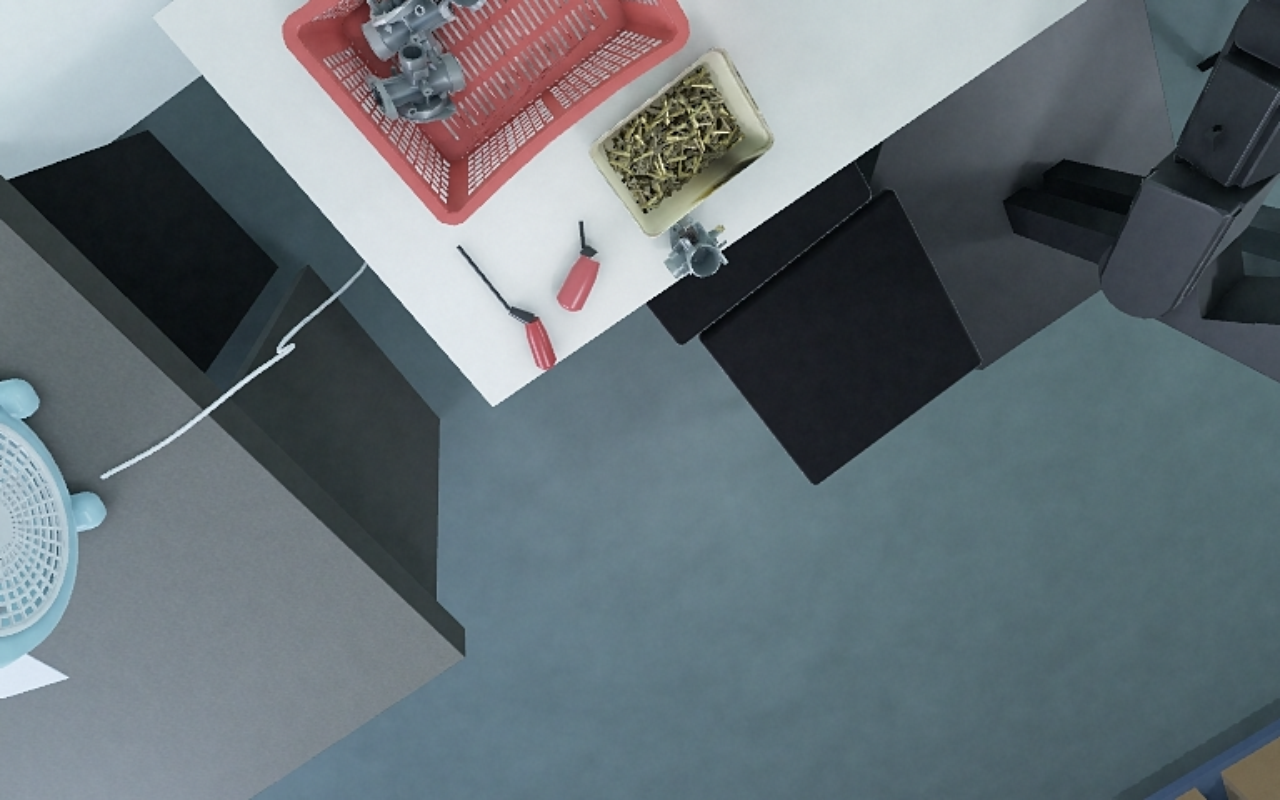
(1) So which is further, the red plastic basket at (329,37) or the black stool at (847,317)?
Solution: the black stool
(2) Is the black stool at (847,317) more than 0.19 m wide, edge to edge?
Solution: yes
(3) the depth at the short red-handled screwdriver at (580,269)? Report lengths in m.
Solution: 0.83 m
